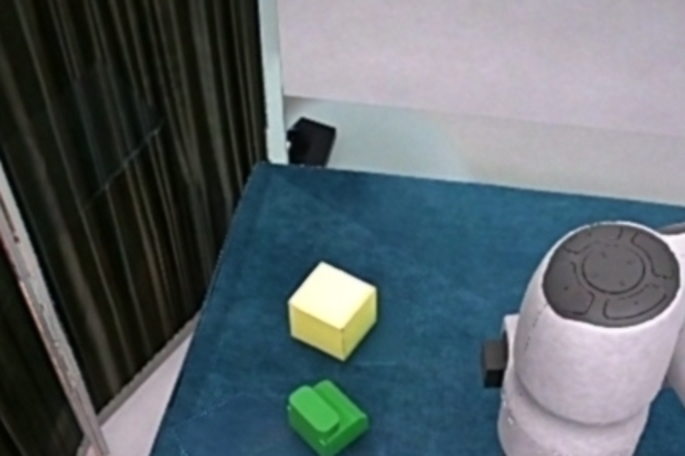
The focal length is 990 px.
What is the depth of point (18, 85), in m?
1.322
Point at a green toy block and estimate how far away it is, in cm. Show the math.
Position in the image: (311, 412)
Edge pixels: (297, 390), (350, 443)
Span in pixels = sqrt((350 - 297)^2 + (443 - 390)^2) = 75 px
Physical span ≈ 8.4 cm
Distance = focal length * physical span / span in pixels = 990 * 8.4 / 75 = 110.9 cm
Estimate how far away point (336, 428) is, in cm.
105.7
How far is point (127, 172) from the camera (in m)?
1.604
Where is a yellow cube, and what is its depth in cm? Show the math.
Position in the image: (320, 324)
Edge pixels: (315, 347), (349, 275)
Span in pixels = sqrt((349 - 315)^2 + (347 - 275)^2) = 80 px
Physical span ≈ 9.5 cm
Distance = focal length * physical span / span in pixels = 990 * 9.5 / 80 = 117.6 cm
